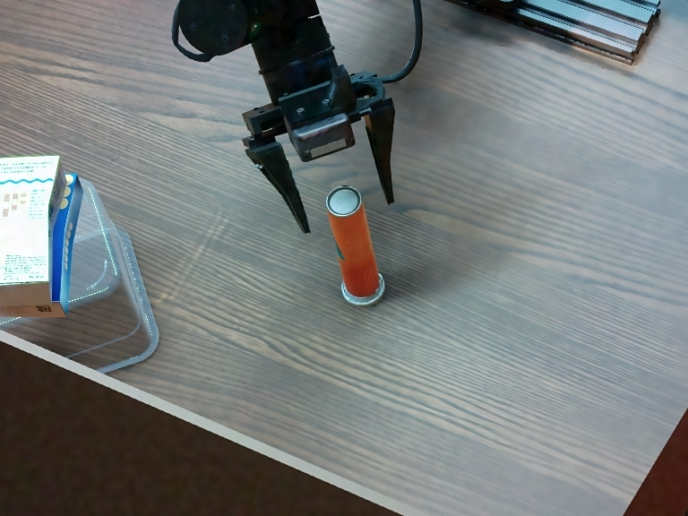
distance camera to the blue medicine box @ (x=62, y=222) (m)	2.13
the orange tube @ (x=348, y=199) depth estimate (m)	2.11
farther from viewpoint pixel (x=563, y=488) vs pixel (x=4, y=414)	pixel (x=563, y=488)
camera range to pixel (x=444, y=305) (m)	2.21
